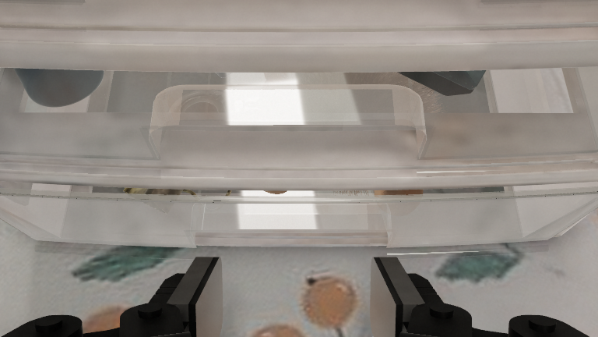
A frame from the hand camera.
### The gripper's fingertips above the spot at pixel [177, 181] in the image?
No

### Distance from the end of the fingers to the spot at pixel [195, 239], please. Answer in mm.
77mm

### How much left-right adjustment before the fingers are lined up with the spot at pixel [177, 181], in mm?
36mm to the left

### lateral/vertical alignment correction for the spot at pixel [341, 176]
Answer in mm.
13mm to the right, 32mm up

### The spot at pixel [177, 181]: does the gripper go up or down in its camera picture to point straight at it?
Up

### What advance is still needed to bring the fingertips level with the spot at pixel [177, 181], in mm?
15mm

